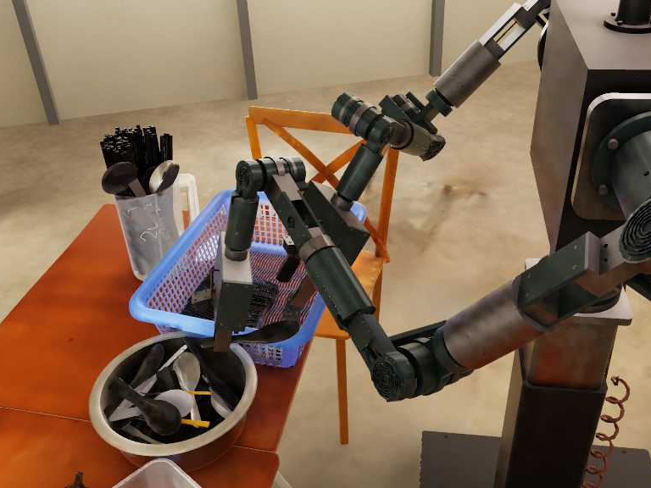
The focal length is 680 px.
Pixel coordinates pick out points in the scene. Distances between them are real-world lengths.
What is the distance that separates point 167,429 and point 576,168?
0.704 meters

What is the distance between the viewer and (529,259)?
1181mm

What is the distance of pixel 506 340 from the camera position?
0.713 meters

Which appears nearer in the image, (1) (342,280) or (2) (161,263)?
(1) (342,280)

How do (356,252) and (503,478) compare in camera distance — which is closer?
(356,252)

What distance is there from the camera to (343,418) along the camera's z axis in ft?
6.632

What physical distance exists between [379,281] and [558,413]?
100.0 centimetres

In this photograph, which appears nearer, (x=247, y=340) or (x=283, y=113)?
(x=247, y=340)

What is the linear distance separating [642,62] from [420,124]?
1.846 ft

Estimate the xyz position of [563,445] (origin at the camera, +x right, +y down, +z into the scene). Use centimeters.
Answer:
(43.0, 36.4, 123.3)

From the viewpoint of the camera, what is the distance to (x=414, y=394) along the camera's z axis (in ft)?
2.692

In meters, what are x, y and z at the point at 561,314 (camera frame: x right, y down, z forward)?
(0.235, 0.070, 0.678)

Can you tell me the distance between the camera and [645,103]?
730 mm

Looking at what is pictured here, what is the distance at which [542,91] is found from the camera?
1.053 meters

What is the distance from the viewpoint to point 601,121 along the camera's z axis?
748 millimetres

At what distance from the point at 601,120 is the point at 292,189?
401 mm

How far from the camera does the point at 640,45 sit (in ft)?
2.663
